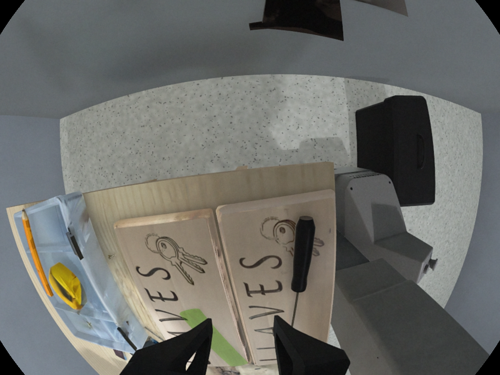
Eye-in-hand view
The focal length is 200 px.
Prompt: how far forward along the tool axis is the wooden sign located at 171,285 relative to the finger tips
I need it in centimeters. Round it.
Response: 9 centimeters.

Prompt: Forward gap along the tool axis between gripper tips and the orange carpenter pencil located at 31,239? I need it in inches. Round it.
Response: 2 inches.

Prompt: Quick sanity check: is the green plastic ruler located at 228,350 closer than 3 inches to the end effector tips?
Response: no

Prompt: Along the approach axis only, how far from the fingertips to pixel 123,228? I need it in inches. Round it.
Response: Around 3 inches to go.

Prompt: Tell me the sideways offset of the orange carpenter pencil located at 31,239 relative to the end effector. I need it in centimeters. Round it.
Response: Probably 35 centimeters left.

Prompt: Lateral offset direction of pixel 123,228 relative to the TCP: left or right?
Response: Easy: left.

